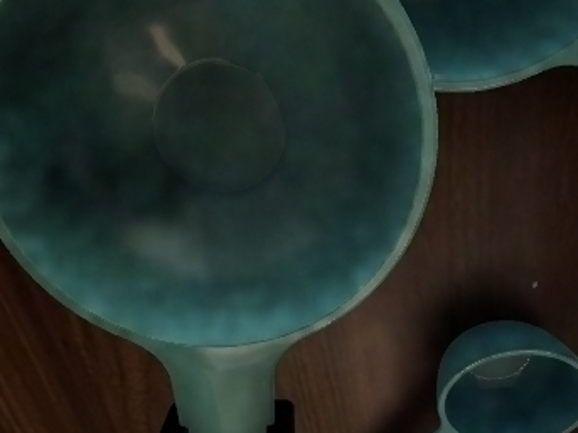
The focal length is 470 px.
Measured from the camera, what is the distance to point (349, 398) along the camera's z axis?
23.4 centimetres

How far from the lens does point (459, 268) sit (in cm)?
20.4

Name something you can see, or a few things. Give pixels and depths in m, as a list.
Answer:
- medium teal measuring cup (235, 80): 0.109 m
- small teal measuring cup (487, 406): 0.223 m

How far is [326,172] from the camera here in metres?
0.11

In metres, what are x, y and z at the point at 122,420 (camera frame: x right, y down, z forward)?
(-0.088, 0.107, 0.240)

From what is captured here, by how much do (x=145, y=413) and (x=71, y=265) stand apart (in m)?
0.17

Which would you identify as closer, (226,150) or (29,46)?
(29,46)

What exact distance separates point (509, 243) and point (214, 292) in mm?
142

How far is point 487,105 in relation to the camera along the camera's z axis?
176 mm

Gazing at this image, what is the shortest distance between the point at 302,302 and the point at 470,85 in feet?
0.22

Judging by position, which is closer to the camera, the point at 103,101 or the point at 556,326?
the point at 103,101

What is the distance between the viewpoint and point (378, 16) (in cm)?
7.8

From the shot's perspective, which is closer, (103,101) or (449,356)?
(103,101)

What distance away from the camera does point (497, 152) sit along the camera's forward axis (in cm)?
18.4

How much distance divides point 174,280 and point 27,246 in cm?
3.3

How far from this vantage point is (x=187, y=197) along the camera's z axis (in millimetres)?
117

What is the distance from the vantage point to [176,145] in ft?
0.38

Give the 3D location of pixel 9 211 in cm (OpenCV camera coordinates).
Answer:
(-5.3, -0.1, 8.7)
